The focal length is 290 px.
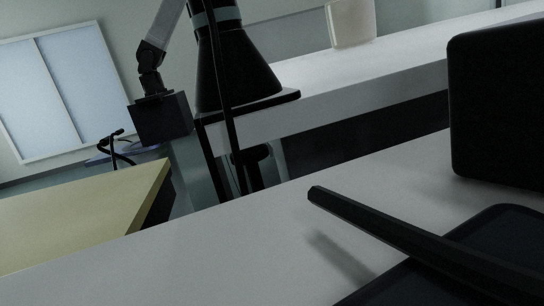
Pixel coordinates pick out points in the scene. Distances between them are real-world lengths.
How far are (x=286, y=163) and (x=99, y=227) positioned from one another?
0.149 meters

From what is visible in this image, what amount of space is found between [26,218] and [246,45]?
0.269m

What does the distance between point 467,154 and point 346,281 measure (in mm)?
67

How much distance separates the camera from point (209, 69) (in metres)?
0.169

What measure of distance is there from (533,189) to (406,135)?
6.90 inches

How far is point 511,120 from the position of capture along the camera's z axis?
0.295 ft

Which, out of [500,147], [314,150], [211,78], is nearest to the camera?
[500,147]

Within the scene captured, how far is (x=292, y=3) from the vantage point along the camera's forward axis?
2123 millimetres

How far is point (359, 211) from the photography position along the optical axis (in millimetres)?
77

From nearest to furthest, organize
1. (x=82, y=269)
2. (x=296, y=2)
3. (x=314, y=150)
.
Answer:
(x=82, y=269), (x=314, y=150), (x=296, y=2)

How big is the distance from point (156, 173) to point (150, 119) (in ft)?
1.876

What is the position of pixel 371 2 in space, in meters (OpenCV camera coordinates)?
(0.285, -0.430, 0.816)

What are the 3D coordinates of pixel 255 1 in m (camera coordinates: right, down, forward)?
(-0.122, -1.101, 2.073)

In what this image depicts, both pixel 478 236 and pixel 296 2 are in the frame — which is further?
pixel 296 2

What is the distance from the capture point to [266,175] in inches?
83.12

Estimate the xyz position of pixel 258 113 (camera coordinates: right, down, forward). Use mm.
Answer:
(-8, -22, 164)

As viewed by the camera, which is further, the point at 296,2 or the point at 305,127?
the point at 296,2

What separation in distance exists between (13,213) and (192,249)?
30.1cm

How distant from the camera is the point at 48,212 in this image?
273 millimetres

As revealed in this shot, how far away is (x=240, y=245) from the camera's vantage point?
10.6cm

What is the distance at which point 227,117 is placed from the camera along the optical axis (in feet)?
0.477

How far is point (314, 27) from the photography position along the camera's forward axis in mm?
2199

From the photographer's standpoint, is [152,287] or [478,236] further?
[152,287]
